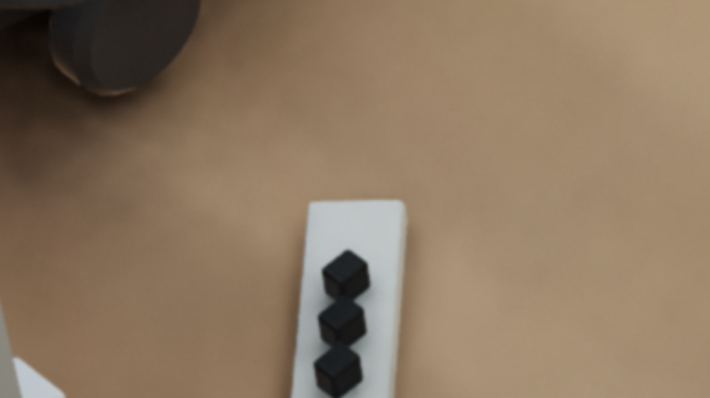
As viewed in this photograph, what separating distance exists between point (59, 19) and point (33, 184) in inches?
5.43

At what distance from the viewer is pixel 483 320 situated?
3.73m

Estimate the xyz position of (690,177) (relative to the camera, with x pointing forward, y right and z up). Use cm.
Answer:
(380.4, 25.9, 1.7)

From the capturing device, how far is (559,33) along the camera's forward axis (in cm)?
392.0

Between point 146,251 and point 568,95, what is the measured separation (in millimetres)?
357

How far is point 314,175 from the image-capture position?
3843mm

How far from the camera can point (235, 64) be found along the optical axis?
12.901ft

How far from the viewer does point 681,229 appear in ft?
12.36

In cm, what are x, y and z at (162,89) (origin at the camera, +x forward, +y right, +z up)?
(392.1, -15.3, 8.7)

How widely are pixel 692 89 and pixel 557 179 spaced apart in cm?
13.8

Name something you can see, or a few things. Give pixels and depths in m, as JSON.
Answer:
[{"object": "power strip", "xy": [350, 311], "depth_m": 3.666}]

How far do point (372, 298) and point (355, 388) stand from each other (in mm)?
87

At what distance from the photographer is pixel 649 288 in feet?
12.24

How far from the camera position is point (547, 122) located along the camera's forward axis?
3857 mm

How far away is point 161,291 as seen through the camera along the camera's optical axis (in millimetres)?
3778
